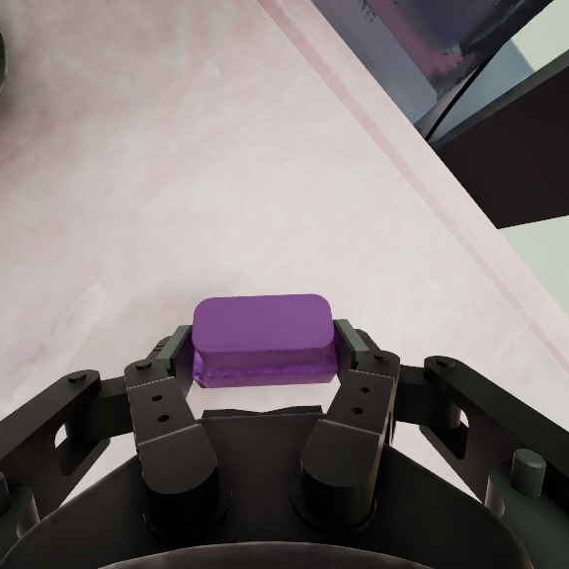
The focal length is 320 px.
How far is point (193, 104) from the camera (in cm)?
19.0
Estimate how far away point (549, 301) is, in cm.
23.6
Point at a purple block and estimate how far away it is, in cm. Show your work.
Pixel: (274, 342)
Opposite edges: (192, 343), (333, 337)
Apparent span = sqrt((333 - 192)^2 + (343 - 337)^2) = 141 px
Real span ≈ 5.4 cm
Distance from the camera = focal length * real span / apparent span = 320 * 5.4 / 141 = 12.3 cm
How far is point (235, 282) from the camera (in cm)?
19.4
